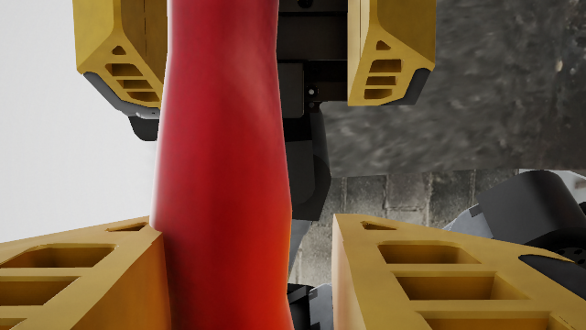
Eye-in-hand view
pixel (353, 90) z distance from camera:
18.2 cm.
pixel (465, 258) distance from viewpoint:
6.1 cm.
viewer distance to pixel (256, 203):
6.9 cm.
pixel (273, 283) z distance from camera:
7.4 cm.
viewer distance to pixel (211, 300):
7.0 cm.
depth to pixel (316, 69):
24.1 cm.
pixel (358, 19) camera range:
16.0 cm.
estimated 3D distance, pixel (358, 19) to pixel (273, 283):
11.0 cm.
